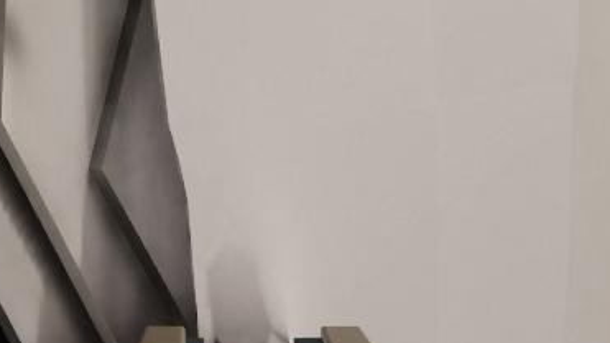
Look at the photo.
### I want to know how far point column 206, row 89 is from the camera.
approximately 173 mm

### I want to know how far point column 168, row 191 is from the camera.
approximately 177 mm

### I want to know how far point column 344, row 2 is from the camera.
approximately 211 mm

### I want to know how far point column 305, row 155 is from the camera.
approximately 193 mm

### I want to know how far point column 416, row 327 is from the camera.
approximately 237 mm

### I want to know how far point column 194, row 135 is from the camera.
approximately 168 mm

